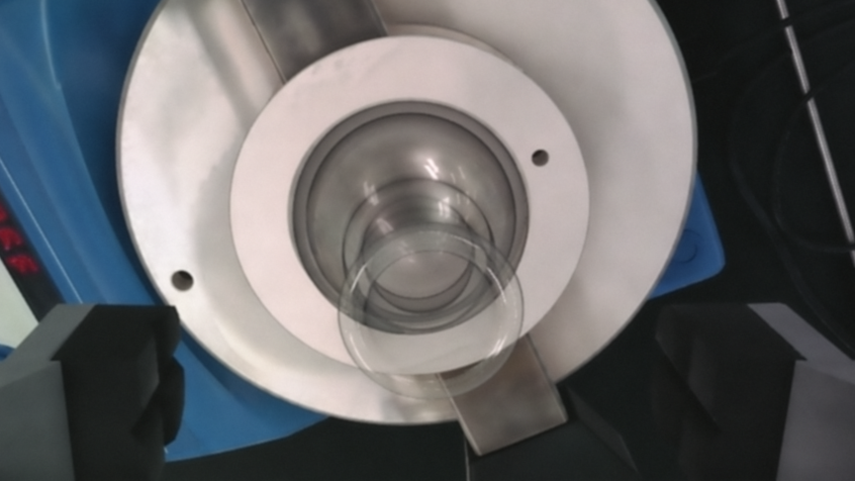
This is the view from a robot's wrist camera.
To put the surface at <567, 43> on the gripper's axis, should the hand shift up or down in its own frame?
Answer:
up
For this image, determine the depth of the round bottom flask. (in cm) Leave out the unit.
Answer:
10.8
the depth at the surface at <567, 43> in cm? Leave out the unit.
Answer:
17.9
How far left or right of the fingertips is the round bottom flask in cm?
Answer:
right: 0.4
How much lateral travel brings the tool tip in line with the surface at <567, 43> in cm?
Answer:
right: 3.9
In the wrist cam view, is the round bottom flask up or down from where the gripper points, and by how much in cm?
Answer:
up: 1.5
